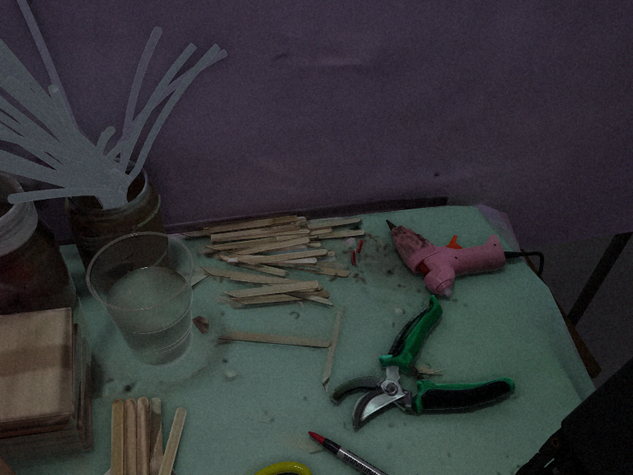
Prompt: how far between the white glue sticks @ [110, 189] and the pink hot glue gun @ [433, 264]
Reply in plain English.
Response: The 3D distance between the white glue sticks @ [110, 189] and the pink hot glue gun @ [433, 264] comes to 356 mm.

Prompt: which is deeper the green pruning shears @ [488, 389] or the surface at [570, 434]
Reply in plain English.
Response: Comparing the green pruning shears @ [488, 389] with the surface at [570, 434], the object at greater depth is the green pruning shears @ [488, 389].

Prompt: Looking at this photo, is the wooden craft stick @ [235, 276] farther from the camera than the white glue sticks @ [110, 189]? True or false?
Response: true

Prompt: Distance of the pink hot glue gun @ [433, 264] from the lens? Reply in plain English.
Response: The depth of the pink hot glue gun @ [433, 264] is 673 mm.

